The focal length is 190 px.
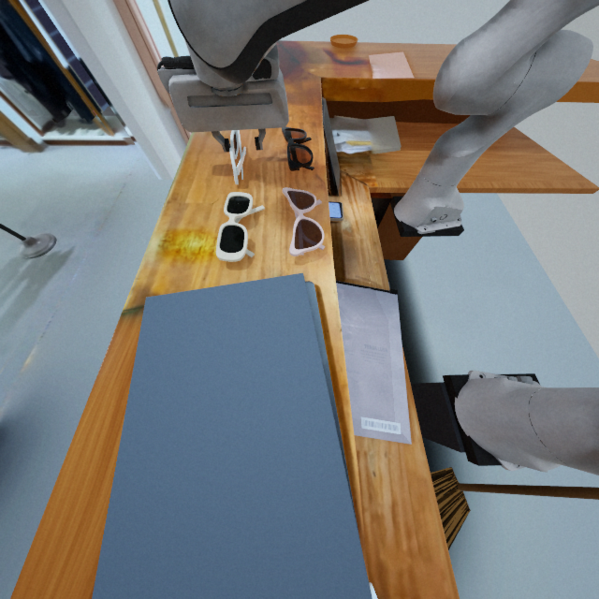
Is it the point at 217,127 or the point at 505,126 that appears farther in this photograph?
the point at 505,126

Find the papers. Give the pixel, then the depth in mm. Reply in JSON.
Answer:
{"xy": [358, 138], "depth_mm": 872}

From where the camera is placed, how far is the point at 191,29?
7.01 inches

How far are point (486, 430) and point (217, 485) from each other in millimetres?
484

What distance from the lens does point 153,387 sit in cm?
22.9

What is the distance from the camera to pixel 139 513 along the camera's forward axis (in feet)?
0.601

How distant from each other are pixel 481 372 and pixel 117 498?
2.190ft

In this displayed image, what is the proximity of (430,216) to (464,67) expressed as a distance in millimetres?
330

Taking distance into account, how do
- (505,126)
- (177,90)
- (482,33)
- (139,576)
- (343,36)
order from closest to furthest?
(139,576), (177,90), (482,33), (505,126), (343,36)

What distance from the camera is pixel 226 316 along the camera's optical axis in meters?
0.266

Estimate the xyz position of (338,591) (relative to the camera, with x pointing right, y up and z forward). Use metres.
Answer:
(0.033, -0.245, 0.162)

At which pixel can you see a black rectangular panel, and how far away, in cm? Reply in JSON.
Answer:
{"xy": [335, 182], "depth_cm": 70.7}

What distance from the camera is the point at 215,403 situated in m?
0.221

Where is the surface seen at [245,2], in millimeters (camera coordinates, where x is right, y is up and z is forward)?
(-44, 243, 158)

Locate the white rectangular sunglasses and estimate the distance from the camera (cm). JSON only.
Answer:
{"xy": [236, 135], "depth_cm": 45.4}

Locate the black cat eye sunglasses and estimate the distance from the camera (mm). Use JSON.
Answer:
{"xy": [302, 153], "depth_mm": 422}

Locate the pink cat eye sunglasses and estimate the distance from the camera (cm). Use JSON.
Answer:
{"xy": [302, 229], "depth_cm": 32.8}

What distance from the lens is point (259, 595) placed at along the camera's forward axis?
0.530 feet

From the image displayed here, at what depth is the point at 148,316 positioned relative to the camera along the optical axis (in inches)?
10.48

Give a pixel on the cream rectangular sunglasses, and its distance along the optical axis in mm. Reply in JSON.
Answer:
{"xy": [235, 238], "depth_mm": 323}

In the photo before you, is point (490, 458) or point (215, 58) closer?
point (215, 58)

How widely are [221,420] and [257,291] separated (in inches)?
6.41

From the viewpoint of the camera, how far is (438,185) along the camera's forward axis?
1.773ft
